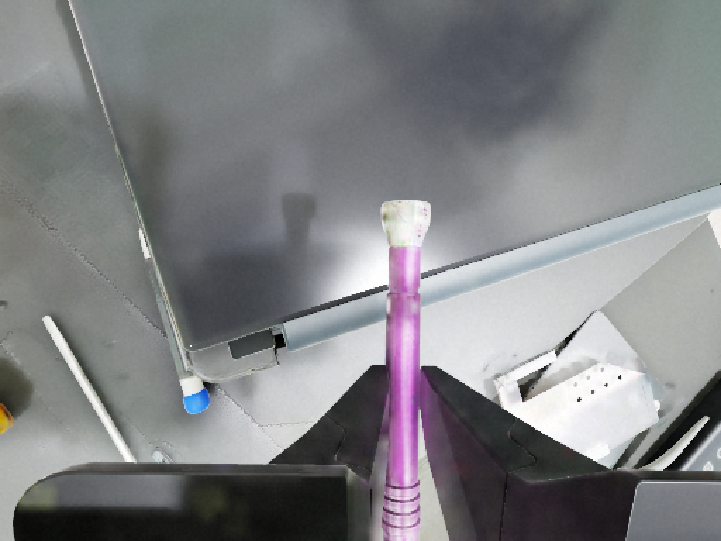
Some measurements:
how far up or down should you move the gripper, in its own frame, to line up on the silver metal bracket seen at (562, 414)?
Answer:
down: 86 mm
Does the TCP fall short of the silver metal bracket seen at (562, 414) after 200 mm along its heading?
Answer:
no
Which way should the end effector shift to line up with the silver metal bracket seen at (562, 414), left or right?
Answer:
right
